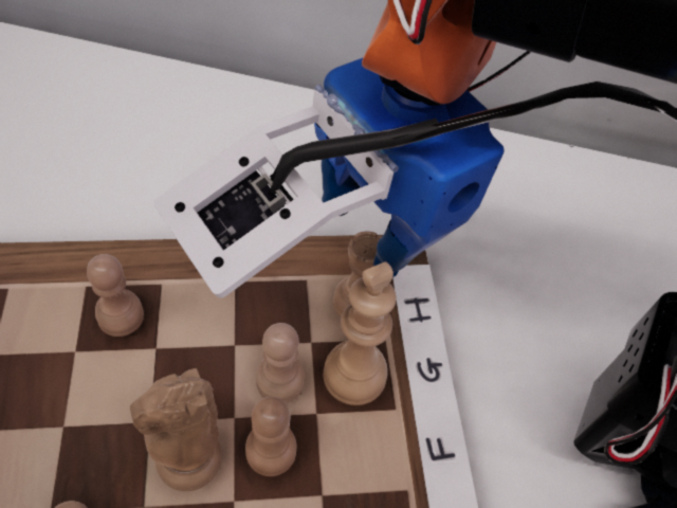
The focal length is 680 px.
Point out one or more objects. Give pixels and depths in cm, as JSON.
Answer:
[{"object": "paper strip", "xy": [433, 437], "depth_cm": 32.8}, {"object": "light tan king", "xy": [353, 365], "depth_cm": 32.1}, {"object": "beige pawn", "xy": [286, 383], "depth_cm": 32.3}, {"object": "light tan knight", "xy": [181, 421], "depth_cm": 26.0}]

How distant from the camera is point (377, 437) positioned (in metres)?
0.33

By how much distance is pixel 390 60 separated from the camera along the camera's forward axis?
8.02 inches

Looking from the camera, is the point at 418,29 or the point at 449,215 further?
the point at 449,215

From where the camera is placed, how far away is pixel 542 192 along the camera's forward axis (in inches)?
17.75

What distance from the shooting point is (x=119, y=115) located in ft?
1.52

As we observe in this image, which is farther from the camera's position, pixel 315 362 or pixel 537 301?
pixel 537 301

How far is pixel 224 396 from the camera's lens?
334 mm

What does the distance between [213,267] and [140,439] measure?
0.436 feet

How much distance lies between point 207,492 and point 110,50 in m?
0.34

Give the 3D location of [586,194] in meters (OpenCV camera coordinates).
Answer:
(0.166, -0.040, 0.453)

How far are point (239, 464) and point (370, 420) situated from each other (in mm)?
66

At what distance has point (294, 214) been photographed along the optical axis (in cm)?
23.0

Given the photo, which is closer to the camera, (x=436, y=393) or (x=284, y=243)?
(x=284, y=243)

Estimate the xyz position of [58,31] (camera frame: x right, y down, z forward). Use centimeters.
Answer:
(-21.7, -17.2, 52.3)

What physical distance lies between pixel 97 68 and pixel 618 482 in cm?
42.8

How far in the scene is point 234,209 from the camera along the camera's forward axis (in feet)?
0.79

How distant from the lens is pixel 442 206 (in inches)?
9.52
